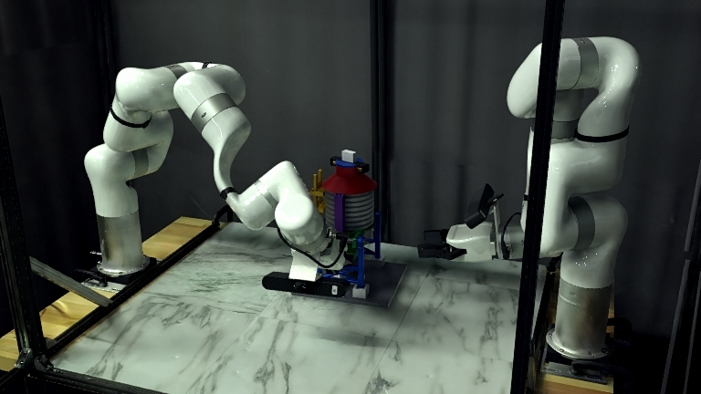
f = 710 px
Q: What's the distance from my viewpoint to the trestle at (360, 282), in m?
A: 1.60 meters
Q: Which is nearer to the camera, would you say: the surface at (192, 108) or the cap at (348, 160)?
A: the surface at (192, 108)
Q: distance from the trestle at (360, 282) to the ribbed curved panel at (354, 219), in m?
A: 0.14 meters
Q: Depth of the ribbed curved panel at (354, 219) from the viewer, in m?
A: 1.59 meters
